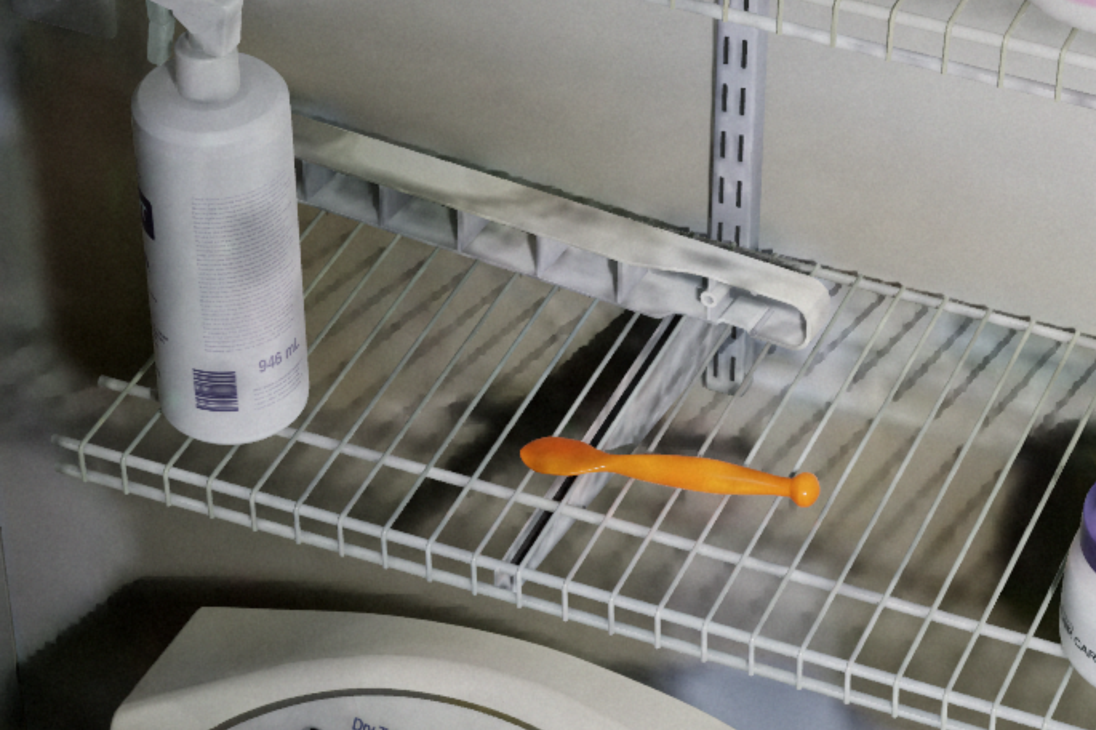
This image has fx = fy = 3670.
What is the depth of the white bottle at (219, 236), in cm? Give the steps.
Real size ≈ 7.9 cm
Edges: (144, 242), (299, 231)
Apparent size = √((299 − 144)² + (242 − 231)²) = 155 px
Depth = focal length × real size / apparent size = 3670 × 7.9 / 155 = 187.1 cm
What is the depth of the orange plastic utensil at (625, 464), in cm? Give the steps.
Real size ≈ 16.0 cm
Edges: (520, 451), (820, 490)
Apparent size = √((820 − 520)² + (490 − 451)²) = 303 px
Depth = focal length × real size / apparent size = 3670 × 16.0 / 303 = 193.8 cm
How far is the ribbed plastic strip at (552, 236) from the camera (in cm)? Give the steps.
Real size ≈ 4.8 cm
Edges: (539, 279), (565, 198)
Apparent size = √((565 − 539)² + (279 − 198)²) = 85 px
Depth = focal length × real size / apparent size = 3670 × 4.8 / 85 = 207.2 cm
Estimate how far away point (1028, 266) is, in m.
2.034
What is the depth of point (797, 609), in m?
2.257
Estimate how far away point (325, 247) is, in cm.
223.6
